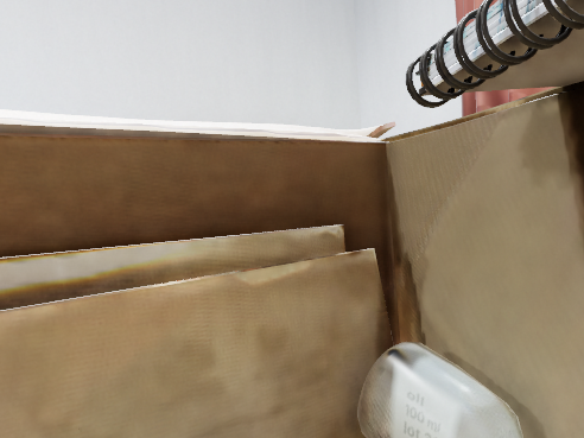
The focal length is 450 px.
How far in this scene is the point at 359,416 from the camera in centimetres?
23.8

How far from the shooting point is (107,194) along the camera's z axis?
0.215 meters

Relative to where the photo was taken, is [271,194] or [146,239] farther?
[271,194]

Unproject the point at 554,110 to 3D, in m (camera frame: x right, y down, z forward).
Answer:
(0.118, -0.049, 0.181)

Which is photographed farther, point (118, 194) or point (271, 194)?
point (271, 194)

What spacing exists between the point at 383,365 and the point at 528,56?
16.8 centimetres

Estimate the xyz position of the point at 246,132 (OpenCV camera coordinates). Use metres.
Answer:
(-0.021, -0.046, 0.256)

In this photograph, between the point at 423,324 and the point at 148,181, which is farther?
the point at 423,324

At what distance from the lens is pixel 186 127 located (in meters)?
0.249

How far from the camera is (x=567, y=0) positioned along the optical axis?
8.8 centimetres

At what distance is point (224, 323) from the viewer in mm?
219

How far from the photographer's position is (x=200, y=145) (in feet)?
0.757

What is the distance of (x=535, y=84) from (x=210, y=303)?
0.171 m

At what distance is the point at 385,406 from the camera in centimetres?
21.7

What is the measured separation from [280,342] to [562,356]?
0.136 m

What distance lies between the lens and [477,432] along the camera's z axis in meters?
0.184

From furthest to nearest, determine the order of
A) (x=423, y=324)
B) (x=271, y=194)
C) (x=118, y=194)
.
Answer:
(x=423, y=324) → (x=271, y=194) → (x=118, y=194)

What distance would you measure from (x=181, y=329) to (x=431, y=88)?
0.143 m

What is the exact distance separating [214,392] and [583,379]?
0.166m

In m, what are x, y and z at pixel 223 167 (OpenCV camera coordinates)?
(-0.029, -0.025, 0.236)

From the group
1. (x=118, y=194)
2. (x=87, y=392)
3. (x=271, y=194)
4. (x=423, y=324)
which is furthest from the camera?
(x=423, y=324)

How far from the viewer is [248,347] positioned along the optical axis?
22.3 cm

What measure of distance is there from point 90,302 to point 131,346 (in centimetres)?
2.3
